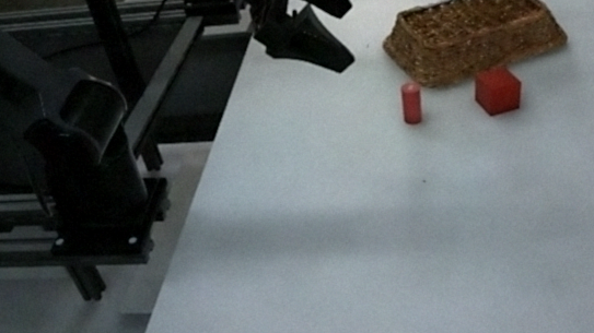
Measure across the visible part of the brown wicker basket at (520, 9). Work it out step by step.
Physical span ≈ 27.9 cm
Opposite edges: (391, 58), (548, 9)
Apparent span = sqrt((548 - 391)^2 + (58 - 9)^2) = 164 px
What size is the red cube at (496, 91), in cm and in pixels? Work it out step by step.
Physical span ≈ 7.7 cm
Opposite edges: (474, 97), (521, 85)
Apparent span = sqrt((521 - 474)^2 + (97 - 85)^2) = 49 px
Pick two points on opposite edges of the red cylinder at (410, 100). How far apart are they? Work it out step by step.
Physical span ≈ 6.5 cm
Opposite edges: (409, 82), (413, 124)
Apparent span = sqrt((413 - 409)^2 + (124 - 82)^2) = 42 px
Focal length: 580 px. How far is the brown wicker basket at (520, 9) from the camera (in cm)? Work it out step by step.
Distance = focal length * physical span / apparent span = 580 * 27.9 / 164 = 98.7 cm
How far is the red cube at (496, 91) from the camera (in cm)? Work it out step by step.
Distance = focal length * physical span / apparent span = 580 * 7.7 / 49 = 91.1 cm
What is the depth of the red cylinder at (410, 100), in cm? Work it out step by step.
Distance = focal length * physical span / apparent span = 580 * 6.5 / 42 = 89.8 cm
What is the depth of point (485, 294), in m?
0.62
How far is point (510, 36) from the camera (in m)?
0.97
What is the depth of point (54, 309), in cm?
101.3
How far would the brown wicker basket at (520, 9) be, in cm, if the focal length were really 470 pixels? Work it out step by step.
Distance = focal length * physical span / apparent span = 470 * 27.9 / 164 = 80.0 cm
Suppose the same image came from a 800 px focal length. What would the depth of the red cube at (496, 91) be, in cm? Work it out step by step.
Distance = focal length * physical span / apparent span = 800 * 7.7 / 49 = 125.7 cm
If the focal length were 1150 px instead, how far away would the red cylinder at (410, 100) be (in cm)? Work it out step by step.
Distance = focal length * physical span / apparent span = 1150 * 6.5 / 42 = 178.0 cm
